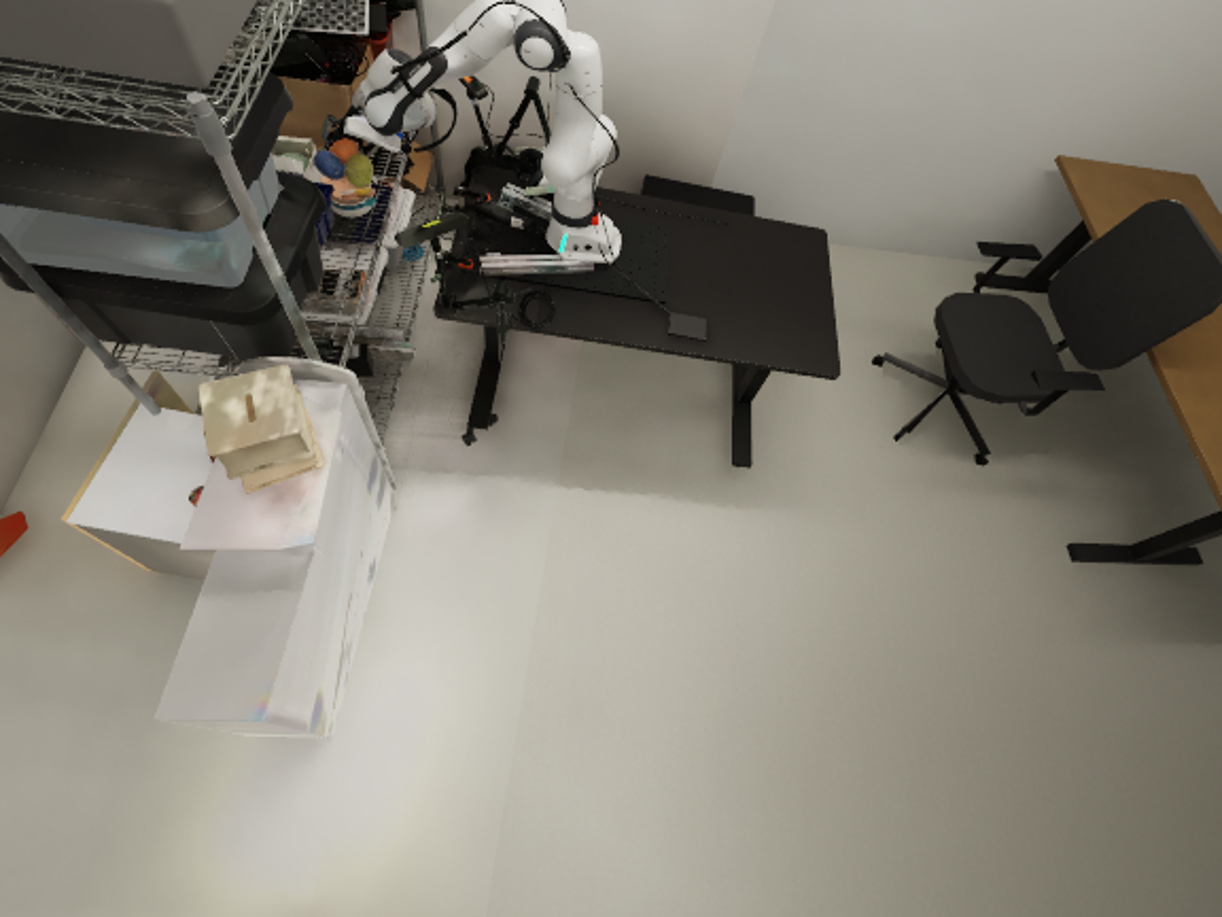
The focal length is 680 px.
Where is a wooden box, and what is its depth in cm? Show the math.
Location: (278, 429)
Edge pixels: (243, 373), (265, 469)
Span in the image = √((265 − 243)² + (469 − 373)²) = 98 px
True span ≈ 20.1 cm
Distance from the camera = focal length × true span / span in the image = 680 × 20.1 / 98 = 139.5 cm
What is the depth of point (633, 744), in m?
2.10
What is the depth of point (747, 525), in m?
2.55
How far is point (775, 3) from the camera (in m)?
2.35
